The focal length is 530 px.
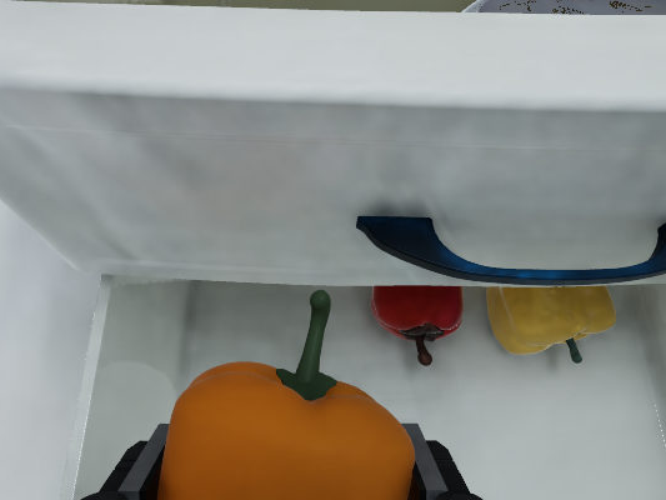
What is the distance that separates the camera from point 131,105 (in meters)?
0.12

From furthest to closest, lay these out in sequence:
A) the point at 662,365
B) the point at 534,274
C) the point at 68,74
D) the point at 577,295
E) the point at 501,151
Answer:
the point at 662,365 → the point at 577,295 → the point at 534,274 → the point at 501,151 → the point at 68,74

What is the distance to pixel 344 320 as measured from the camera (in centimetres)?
39.8

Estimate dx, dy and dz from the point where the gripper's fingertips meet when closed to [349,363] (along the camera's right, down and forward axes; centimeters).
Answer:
(2.5, 1.9, 22.3)

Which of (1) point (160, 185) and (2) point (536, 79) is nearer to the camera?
(2) point (536, 79)

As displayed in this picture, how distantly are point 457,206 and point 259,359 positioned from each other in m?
0.24

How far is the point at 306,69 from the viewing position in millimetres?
123

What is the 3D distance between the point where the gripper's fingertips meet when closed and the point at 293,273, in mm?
92

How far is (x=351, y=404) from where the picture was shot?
0.447ft

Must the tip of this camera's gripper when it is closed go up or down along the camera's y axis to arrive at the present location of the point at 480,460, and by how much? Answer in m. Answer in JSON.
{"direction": "down", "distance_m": 0.079}

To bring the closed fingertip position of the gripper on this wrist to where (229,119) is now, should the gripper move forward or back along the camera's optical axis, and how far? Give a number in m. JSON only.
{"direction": "back", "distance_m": 0.032}

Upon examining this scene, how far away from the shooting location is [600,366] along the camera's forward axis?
1.296ft

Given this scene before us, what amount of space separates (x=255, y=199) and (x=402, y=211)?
0.163 feet

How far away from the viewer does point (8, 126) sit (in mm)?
136

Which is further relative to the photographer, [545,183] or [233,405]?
[545,183]

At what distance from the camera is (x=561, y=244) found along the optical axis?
210 millimetres

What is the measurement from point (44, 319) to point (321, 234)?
1.006ft

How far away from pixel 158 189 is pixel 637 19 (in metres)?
0.14

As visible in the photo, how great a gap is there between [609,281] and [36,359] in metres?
0.38

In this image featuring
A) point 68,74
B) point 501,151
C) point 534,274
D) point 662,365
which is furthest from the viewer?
point 662,365

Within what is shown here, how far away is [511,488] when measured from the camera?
0.36m

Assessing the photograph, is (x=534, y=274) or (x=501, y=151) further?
(x=534, y=274)

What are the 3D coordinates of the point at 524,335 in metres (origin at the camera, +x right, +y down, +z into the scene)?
(0.127, 0.057, 0.362)

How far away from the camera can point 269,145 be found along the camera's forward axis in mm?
143

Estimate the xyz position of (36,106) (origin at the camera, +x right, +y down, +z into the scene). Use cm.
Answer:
(-7.2, -3.5, 12.6)

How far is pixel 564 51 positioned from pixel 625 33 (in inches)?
0.66

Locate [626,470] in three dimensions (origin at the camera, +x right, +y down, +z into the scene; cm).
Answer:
(19.5, 14.7, 36.6)
